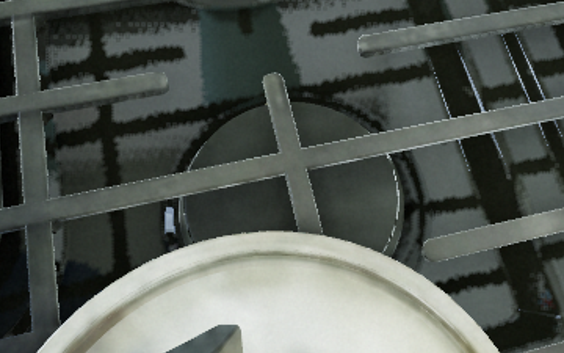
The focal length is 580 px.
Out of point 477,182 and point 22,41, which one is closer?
point 22,41

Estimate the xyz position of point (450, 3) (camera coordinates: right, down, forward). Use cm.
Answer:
(9.6, -9.8, 32.5)

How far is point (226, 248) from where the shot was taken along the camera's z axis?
0.744 ft

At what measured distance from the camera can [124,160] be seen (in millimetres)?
315

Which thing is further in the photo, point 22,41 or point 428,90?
point 428,90

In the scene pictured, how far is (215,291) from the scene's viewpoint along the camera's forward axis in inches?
8.81

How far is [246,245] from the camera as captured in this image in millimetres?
227

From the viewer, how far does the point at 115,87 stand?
0.866 ft

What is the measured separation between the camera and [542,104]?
251 millimetres

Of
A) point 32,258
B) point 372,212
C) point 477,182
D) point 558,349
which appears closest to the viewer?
point 558,349

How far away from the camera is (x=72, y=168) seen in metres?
0.315

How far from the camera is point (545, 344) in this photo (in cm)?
24.8

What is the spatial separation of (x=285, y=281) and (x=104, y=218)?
0.395 feet

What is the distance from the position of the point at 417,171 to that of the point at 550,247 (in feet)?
0.257

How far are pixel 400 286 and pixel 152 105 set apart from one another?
178mm

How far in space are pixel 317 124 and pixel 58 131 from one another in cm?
13.8

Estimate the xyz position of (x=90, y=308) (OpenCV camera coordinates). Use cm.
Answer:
(-6.9, 4.8, 22.1)

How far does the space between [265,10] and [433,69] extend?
0.347ft

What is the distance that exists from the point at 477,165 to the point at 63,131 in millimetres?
220

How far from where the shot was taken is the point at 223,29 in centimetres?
34.8

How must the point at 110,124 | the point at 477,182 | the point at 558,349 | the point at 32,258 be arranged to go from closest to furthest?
the point at 558,349, the point at 32,258, the point at 477,182, the point at 110,124

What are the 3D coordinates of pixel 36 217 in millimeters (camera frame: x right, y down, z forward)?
(-95, 16, 241)
